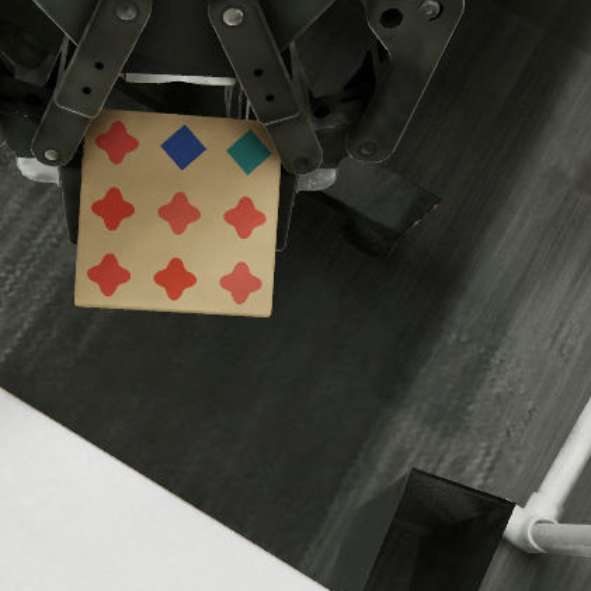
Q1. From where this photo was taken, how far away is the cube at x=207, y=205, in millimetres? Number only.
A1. 257

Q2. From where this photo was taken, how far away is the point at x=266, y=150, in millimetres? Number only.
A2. 259

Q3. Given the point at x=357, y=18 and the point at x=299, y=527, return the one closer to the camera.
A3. point at x=299, y=527

